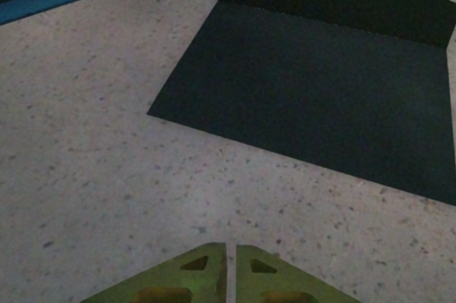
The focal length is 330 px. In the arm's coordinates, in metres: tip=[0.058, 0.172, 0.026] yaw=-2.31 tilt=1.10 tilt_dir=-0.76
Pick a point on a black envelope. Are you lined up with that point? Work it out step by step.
Black envelope: pixel (348, 107)
Spot straight below the gripper: (230, 301)
Offset right in the picture: about 0.069 m
Offset up in the picture: about 0.107 m
Picture right, in the arm's axes = (cos(yaw), sin(yaw)) = (cos(-2.31), sin(-2.31)) = (-0.674, -0.739)
Picture up, in the arm's axes = (-sin(yaw), cos(yaw)) = (0.739, -0.674)
Move = offset right * picture right + offset up * picture up = 0.069 * (-0.674, -0.739) + 0.107 * (0.739, -0.674) = (0.033, -0.123) m
New position = tip + move = (0.058, 0.172) + (0.033, -0.123) = (0.091, 0.049) m
Length of the move = sqrt(0.033^2 + (-0.123)^2) = 0.127 m
Lined up (within 0.02 m)? 0.127 >= 0.02, so no
